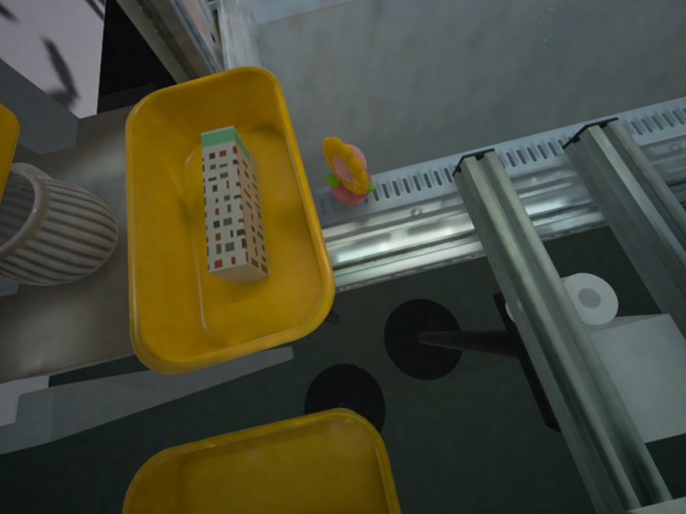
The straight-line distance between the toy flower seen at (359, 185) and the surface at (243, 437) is 10 inches.
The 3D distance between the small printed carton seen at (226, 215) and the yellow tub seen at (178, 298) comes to 3 inches.
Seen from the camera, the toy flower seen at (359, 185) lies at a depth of 8 inches.
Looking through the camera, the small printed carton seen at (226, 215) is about 8 inches away.
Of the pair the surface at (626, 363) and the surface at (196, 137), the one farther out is the surface at (196, 137).
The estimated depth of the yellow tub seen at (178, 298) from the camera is 8 inches.
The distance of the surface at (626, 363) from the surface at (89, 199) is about 18 inches.
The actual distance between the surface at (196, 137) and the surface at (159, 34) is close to 4 inches.
